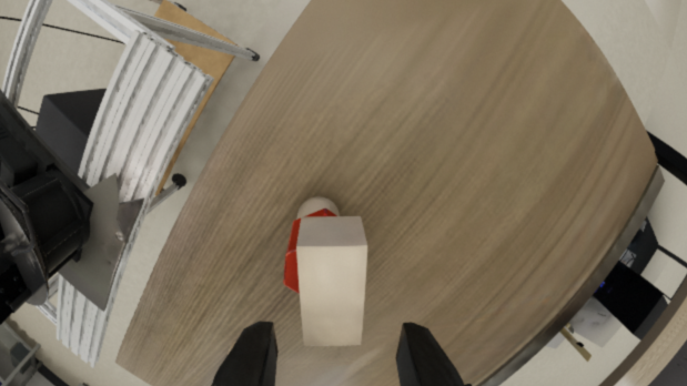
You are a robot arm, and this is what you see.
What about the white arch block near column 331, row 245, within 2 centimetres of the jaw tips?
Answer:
no
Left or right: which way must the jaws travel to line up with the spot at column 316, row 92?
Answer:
left
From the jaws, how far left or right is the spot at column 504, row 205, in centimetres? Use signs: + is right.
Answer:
+14.5
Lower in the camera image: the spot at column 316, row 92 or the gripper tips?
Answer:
the gripper tips
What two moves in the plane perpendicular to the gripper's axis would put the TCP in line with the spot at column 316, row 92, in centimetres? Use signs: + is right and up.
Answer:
-1.2, +9.7
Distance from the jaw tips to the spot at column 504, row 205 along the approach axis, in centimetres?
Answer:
11.8
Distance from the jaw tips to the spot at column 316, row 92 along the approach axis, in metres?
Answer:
0.118
